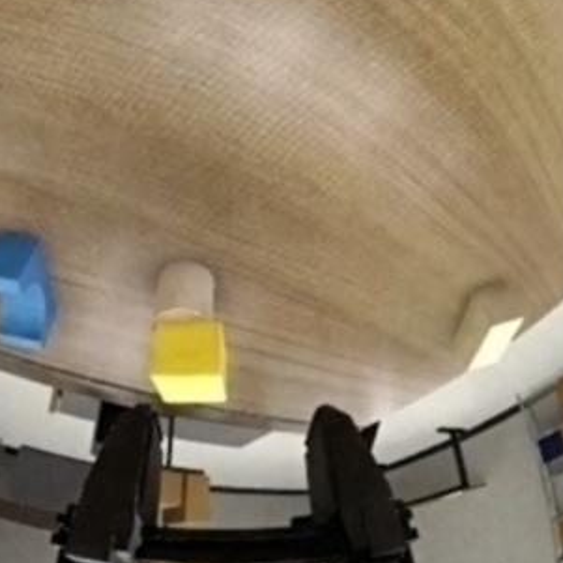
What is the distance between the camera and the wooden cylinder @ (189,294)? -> 0.148 m.
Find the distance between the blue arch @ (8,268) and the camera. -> 0.117 m.
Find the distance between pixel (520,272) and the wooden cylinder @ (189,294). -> 0.216 m.
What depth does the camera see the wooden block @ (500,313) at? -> 0.191 m.
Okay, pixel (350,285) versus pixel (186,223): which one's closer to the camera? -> Pixel (186,223).
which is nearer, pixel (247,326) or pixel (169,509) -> Pixel (247,326).
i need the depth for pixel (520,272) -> 0.199 m.
